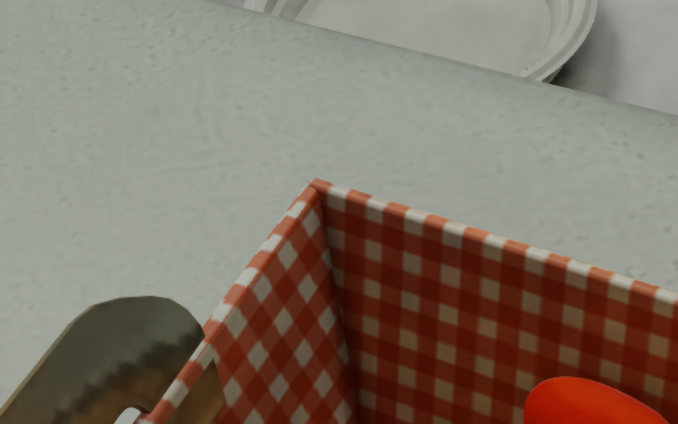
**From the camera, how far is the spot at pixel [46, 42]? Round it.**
25 inches

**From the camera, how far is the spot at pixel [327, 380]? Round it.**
16 inches

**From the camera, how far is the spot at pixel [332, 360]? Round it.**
16 inches

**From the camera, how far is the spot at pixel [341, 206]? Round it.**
16 inches

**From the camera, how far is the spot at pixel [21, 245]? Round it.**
22 inches

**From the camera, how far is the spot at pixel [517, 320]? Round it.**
15 inches

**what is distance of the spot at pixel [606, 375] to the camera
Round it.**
15 inches

